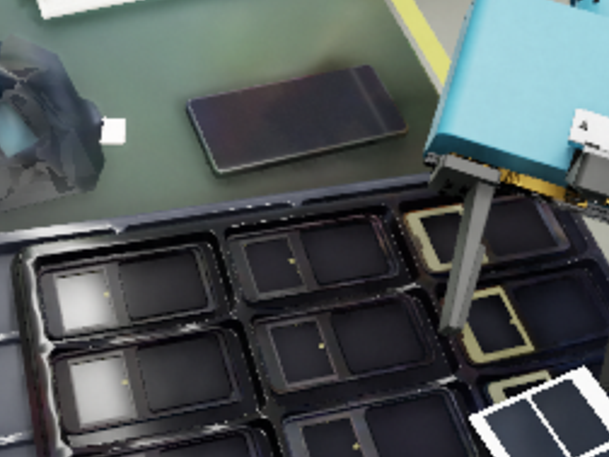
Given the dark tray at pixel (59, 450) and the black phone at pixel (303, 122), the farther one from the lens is the black phone.
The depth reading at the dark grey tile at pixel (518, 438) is 58.6 cm.
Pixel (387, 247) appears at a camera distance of 65.7 cm.
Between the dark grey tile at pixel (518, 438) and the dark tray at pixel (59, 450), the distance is 25.4 cm.
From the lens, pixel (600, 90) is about 48.5 cm away.
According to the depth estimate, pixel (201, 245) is 63.9 cm from the camera.
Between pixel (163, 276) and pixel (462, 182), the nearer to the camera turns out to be pixel (462, 182).
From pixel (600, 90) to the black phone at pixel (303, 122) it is 29.1 cm.
